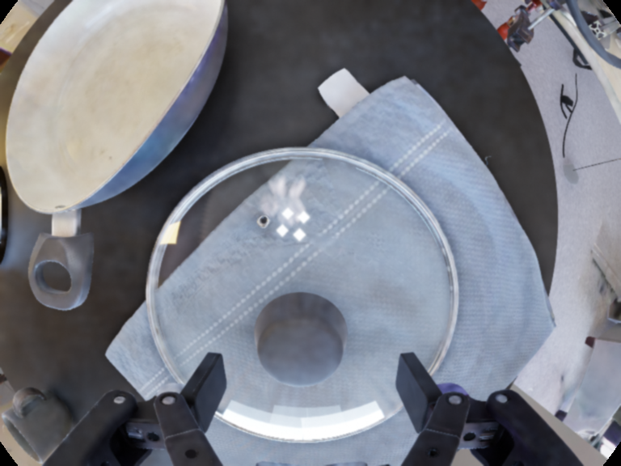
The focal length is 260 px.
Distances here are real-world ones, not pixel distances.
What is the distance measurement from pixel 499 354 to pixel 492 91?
0.924 ft

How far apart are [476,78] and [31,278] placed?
1.471 feet

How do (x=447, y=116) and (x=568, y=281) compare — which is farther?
(x=568, y=281)

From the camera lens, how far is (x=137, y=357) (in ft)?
0.608

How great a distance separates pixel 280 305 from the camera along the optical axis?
0.157 metres

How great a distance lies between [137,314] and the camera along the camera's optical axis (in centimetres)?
18.9

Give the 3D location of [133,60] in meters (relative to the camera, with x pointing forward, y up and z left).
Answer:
(0.178, 0.177, 0.182)

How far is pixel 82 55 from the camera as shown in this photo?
6.67 inches

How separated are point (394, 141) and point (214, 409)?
20.9 centimetres

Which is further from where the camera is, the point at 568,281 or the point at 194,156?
the point at 568,281

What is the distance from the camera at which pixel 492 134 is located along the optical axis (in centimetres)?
19.8

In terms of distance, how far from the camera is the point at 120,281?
0.640 ft

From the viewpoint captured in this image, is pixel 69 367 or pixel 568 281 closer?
pixel 69 367

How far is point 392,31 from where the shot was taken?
19.0cm

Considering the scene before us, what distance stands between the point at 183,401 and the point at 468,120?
0.936 feet

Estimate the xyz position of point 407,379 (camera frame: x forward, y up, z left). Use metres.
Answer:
(0.095, -0.064, -0.043)

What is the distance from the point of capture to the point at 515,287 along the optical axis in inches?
7.69
